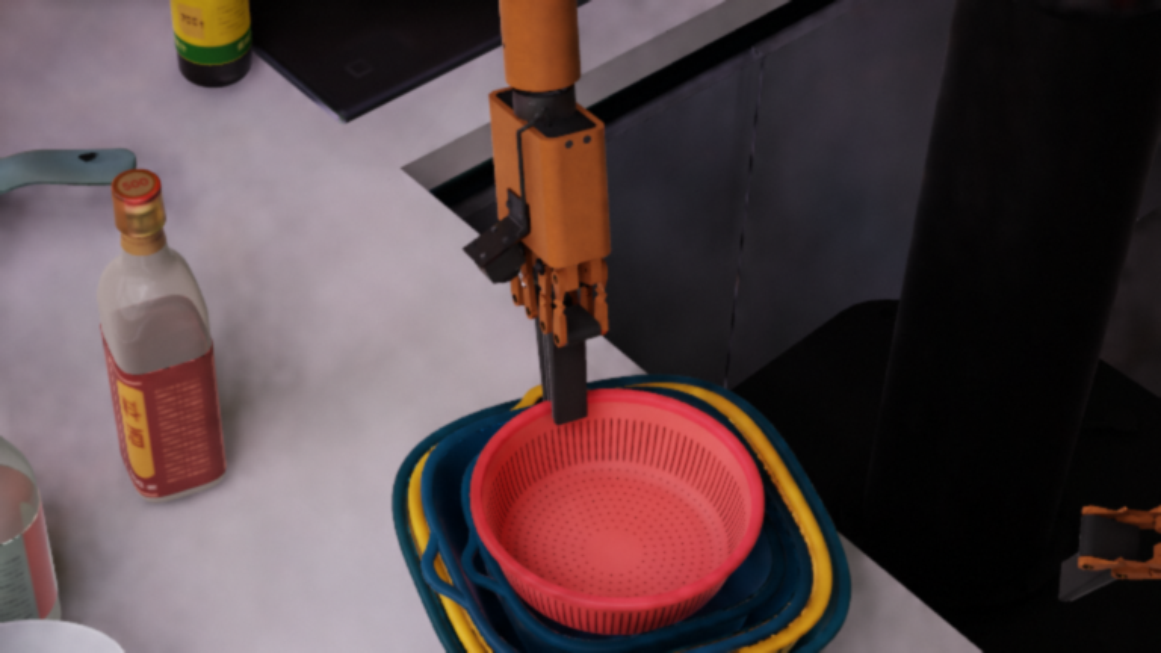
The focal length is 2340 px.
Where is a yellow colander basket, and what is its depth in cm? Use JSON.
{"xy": [795, 501], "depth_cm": 142.0}
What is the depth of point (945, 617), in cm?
188.5
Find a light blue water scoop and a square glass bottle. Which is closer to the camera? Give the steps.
Light blue water scoop: at (62, 160), depth ≈ 161.8 cm
Square glass bottle: at (176, 366), depth ≈ 145.7 cm
Compare the depths: 145.7 < 161.8
Answer: square glass bottle
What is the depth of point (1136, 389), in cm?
207.6
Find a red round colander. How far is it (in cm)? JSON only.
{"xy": [643, 463], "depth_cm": 146.0}
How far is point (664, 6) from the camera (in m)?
1.95
